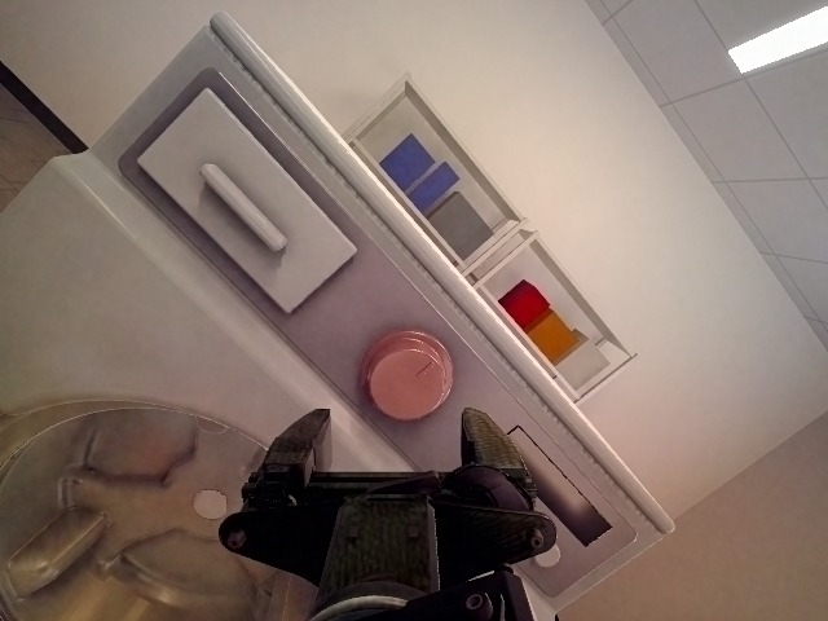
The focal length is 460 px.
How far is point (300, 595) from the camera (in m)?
0.364
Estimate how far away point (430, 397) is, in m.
0.235
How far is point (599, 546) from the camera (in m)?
0.280
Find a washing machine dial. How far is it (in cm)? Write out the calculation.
Pixel: (405, 379)
Opposite edges: (373, 405), (438, 341)
Apparent span = √((438 − 373)² + (405 − 341)²) = 91 px
Real span ≈ 4.6 cm
Depth = focal length × real span ÷ apparent span = 460 × 4.6 ÷ 91 = 23.3 cm
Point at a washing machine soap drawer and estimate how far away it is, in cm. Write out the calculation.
Pixel: (242, 190)
Opposite edges: (172, 124), (324, 280)
Apparent span = √((324 − 172)² + (280 − 124)²) = 218 px
Real span ≈ 10.0 cm
Depth = focal length × real span ÷ apparent span = 460 × 10.0 ÷ 218 = 21.1 cm
